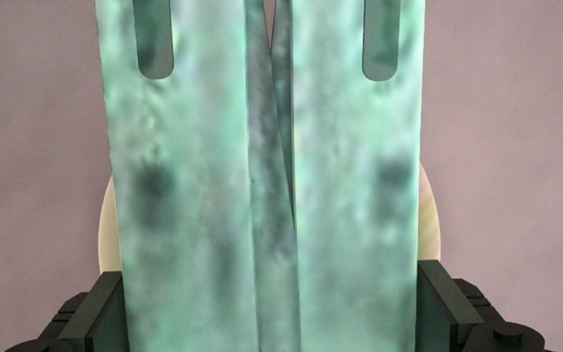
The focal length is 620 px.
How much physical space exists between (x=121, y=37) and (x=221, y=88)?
22mm

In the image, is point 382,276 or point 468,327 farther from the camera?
point 382,276

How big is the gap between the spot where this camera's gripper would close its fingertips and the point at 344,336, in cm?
2.1

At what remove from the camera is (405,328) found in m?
0.14

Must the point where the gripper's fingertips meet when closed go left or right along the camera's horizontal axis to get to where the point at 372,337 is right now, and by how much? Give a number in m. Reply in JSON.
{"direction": "right", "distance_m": 0.023}

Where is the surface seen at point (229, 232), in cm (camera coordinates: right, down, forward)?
(-1.1, 1.2, 13.4)

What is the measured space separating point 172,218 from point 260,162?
0.02m

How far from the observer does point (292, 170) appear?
0.436 ft

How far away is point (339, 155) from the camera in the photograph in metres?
0.13

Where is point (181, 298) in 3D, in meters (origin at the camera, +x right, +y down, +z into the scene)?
(-0.022, 0.027, 0.137)

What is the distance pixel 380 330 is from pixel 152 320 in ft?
0.17

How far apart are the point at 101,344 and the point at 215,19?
6.7 centimetres

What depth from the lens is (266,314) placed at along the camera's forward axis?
14.1 centimetres

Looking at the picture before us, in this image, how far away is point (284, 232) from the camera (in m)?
0.14

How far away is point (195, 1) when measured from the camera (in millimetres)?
121

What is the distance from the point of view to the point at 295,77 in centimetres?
12.6

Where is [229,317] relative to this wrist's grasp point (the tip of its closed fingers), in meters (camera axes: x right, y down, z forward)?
(-0.009, 0.000, -0.014)

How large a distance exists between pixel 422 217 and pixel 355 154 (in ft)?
0.21

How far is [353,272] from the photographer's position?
0.448ft

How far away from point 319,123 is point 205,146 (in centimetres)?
2.4

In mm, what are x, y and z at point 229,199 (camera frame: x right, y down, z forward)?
(-11, 5, 132)

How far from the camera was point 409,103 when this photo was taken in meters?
0.13

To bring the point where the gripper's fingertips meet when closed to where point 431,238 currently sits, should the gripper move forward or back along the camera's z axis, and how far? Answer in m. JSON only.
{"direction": "forward", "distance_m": 0.037}
